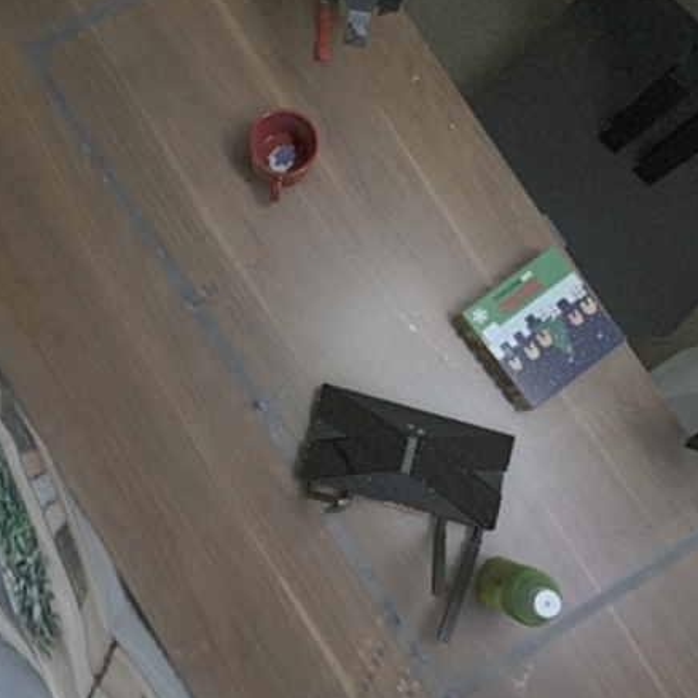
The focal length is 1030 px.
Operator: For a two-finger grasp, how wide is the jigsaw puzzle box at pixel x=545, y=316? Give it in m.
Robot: approx. 0.16 m
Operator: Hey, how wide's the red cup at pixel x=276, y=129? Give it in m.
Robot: approx. 0.10 m
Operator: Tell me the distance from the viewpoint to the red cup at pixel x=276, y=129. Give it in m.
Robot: approx. 1.41 m
